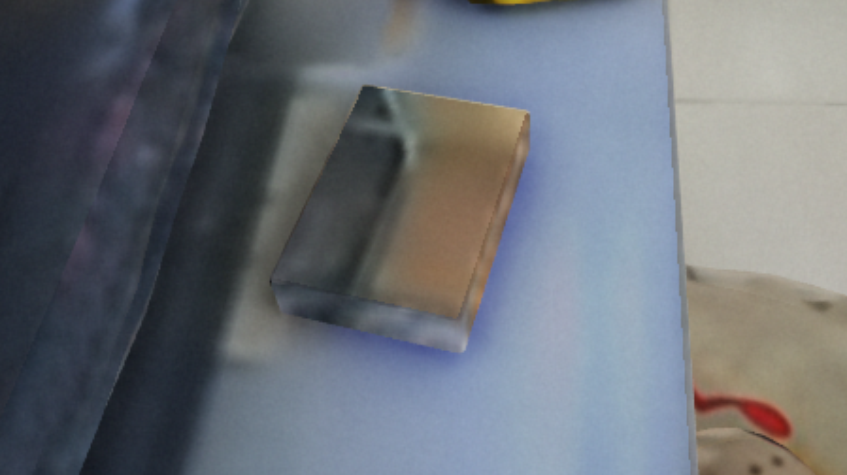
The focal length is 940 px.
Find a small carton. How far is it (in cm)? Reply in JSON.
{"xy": [438, 193], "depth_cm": 28.2}
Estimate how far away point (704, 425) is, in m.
0.528
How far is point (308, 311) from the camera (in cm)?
27.6
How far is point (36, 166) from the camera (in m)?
0.267
